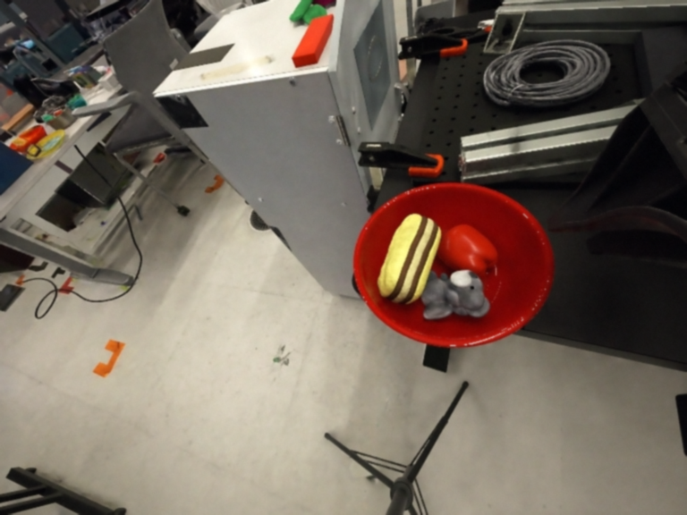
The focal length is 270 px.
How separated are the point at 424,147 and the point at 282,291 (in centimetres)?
92.8

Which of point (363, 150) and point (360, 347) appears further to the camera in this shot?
point (360, 347)

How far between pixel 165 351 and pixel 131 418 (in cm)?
26.0

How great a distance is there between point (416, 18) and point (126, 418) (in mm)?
2252

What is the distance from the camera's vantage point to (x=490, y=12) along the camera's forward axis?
1.636 ft

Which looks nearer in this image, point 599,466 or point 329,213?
point 329,213

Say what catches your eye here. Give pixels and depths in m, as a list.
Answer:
- light stand (403, 485): 0.472 m
- red toy vegetable (460, 249): 0.244 m
- orange red block (313, 33): 0.321 m
- small grey plush animal (443, 298): 0.238 m

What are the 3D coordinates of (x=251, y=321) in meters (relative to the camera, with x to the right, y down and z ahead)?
(-0.385, 0.269, 1.122)

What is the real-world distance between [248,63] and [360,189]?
234mm

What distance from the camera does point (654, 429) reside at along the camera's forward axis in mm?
659

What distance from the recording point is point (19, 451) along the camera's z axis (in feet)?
3.698

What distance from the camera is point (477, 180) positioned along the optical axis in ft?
0.957

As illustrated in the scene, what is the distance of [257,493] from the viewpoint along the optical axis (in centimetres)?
82.2

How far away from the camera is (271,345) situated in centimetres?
104.6

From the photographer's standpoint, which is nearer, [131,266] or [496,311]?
[496,311]

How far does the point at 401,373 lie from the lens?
874mm

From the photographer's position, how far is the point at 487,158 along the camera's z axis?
26.6cm

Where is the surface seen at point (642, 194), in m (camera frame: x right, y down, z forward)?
(0.139, -0.029, 0.124)
